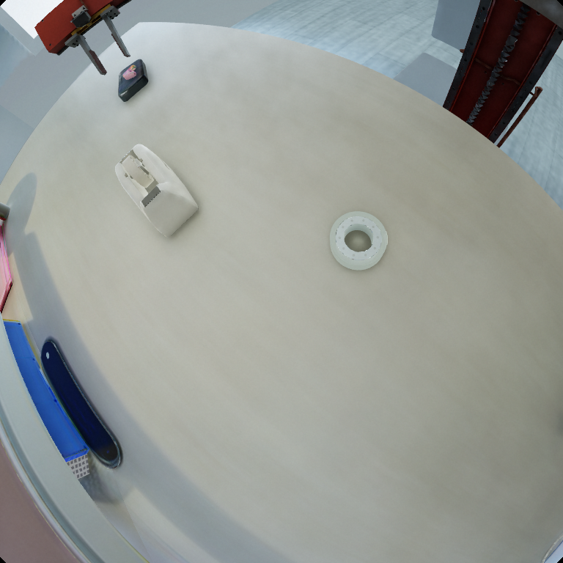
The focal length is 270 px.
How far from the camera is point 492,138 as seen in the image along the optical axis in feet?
1.28

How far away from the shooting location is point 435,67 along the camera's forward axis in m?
0.66

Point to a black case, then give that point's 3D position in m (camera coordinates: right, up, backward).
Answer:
[124,91], at (-0.270, 0.327, -0.331)

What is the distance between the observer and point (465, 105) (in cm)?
40.6

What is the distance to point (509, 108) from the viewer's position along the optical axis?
0.30 meters

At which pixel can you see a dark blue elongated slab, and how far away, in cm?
(96, 430), 25.1 cm

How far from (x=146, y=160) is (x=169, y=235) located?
8.8 centimetres

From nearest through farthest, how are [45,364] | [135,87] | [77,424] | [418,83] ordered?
[77,424], [45,364], [135,87], [418,83]

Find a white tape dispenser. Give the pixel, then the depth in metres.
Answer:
(168,194), 0.230 metres

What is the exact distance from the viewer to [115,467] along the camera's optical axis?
240mm

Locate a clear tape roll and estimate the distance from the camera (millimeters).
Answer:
[341, 249], 223 millimeters

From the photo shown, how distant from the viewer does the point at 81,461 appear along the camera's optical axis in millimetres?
234

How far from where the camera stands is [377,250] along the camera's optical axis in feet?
0.71

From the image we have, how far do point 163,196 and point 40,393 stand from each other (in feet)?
1.08

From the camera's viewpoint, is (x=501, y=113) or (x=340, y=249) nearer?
(x=340, y=249)

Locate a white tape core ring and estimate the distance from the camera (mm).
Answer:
(144, 177), 245 mm

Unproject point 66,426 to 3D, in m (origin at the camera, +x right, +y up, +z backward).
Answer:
(-0.289, -0.194, -0.246)

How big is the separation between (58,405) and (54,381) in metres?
0.04

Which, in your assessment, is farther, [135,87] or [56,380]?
[135,87]

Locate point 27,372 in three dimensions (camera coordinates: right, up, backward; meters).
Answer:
(-0.369, -0.131, -0.255)

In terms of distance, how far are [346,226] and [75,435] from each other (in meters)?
0.42

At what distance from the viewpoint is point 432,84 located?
0.65m
